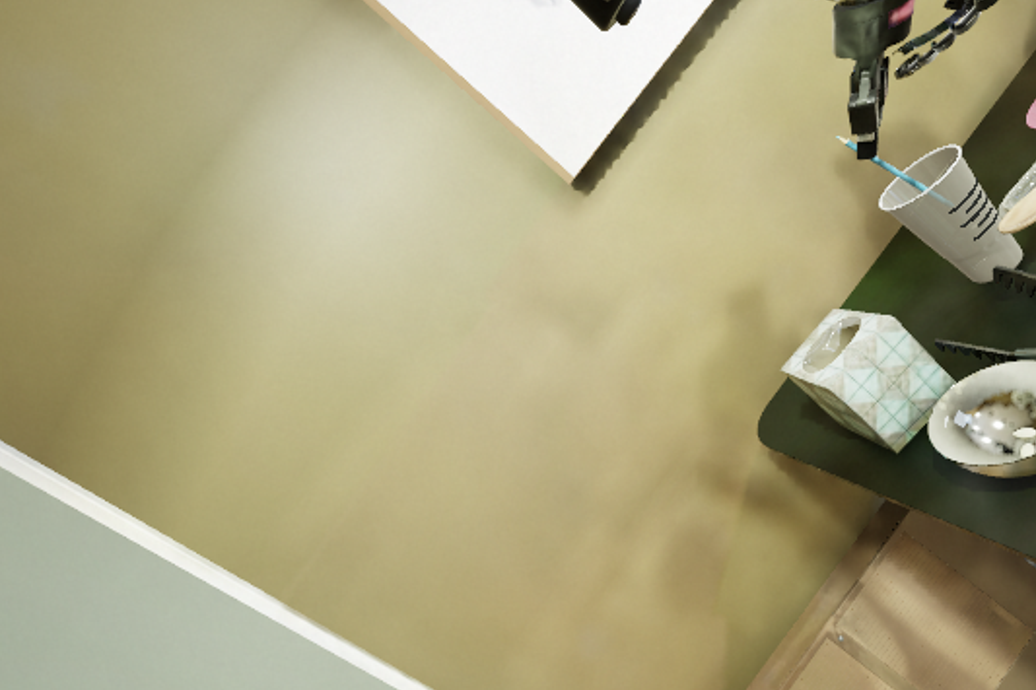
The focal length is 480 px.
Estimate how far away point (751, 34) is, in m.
0.805
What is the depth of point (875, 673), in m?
0.875
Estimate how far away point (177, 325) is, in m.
0.692
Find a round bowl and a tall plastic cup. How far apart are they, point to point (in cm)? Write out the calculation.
Round bowl: at (1013, 391), depth ≈ 48.4 cm
Tall plastic cup: at (935, 222), depth ≈ 59.6 cm
Difference across the image ≈ 20.7 cm
Depth difference = 59.6 - 48.4 = 11.2 cm
Straight-line distance = √(difference across the image² + depth difference²) = √(20.7² + 11.2²) = 23.5 cm
